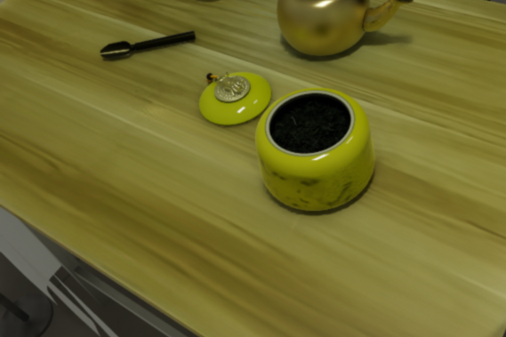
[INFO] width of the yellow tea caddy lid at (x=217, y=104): 97mm
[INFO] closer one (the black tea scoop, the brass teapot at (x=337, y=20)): the brass teapot
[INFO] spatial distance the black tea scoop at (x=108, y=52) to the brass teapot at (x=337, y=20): 364mm
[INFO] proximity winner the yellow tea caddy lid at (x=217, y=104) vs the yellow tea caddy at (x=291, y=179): the yellow tea caddy
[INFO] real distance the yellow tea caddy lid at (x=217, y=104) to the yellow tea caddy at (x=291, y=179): 205mm
